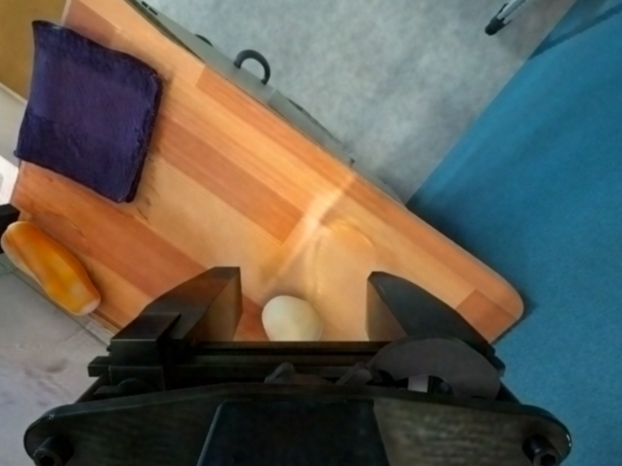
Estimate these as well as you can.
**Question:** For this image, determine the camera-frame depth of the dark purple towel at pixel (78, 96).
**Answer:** Roughly 0.223 metres

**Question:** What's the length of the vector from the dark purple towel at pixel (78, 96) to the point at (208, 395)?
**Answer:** Roughly 0.265 metres

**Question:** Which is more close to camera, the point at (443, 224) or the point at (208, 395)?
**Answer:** The point at (208, 395)

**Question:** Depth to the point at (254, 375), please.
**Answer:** Roughly 0.073 metres

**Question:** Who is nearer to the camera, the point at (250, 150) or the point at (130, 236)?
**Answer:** The point at (250, 150)

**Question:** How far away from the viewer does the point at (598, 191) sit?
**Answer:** Roughly 0.245 metres

